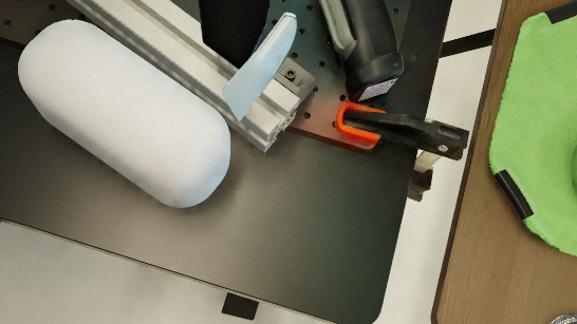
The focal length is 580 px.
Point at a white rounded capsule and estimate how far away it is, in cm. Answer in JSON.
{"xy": [87, 84], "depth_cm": 37.3}
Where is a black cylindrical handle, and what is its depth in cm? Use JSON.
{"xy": [347, 21], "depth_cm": 45.7}
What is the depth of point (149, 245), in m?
0.437
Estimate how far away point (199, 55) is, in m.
0.451
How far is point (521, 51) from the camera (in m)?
0.599
